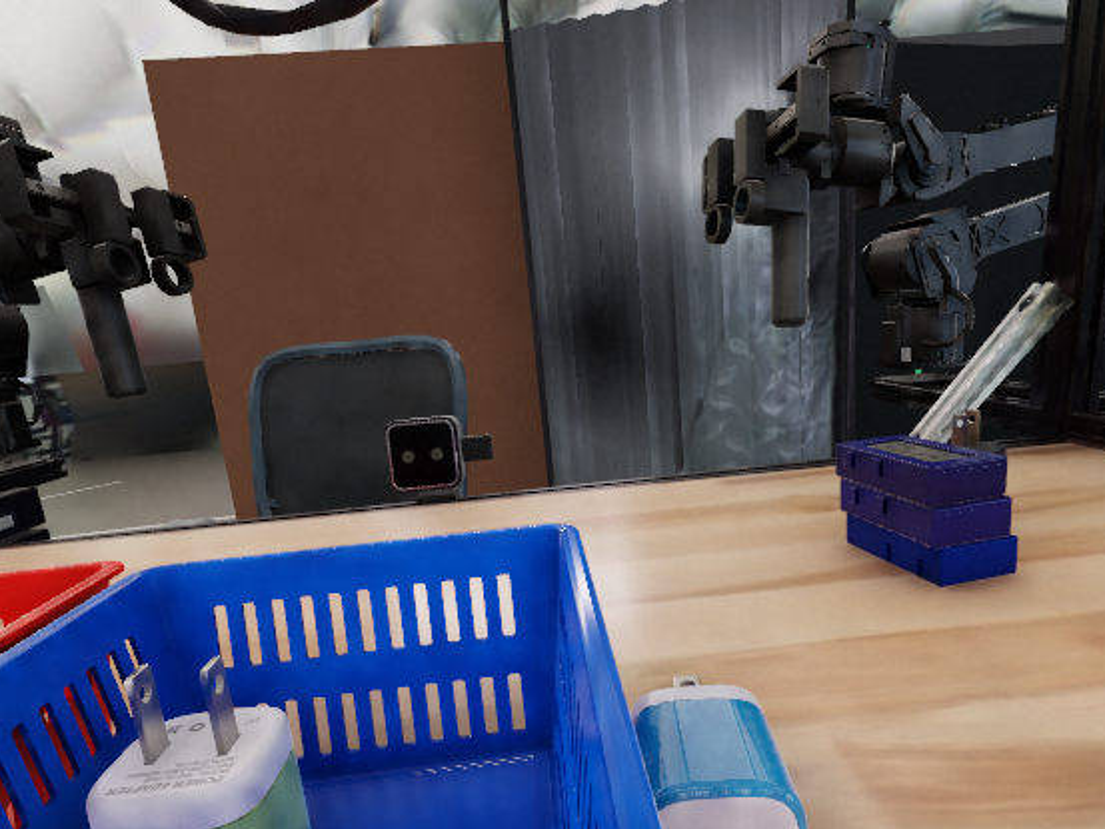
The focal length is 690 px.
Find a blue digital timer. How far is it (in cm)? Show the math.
Position in the image: (890, 464)
Edges: (835, 454), (1006, 488)
Size in the image = sqrt((1006 - 835)^2 + (488 - 454)^2) = 174 px
Real size ≈ 6.5 cm
Distance = focal length * real size / size in the image = 690 * 6.5 / 174 = 25.8 cm
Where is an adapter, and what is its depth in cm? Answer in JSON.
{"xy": [194, 826], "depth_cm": 11.3}
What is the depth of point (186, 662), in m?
0.169
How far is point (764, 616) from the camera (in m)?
0.243
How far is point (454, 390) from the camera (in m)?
1.418
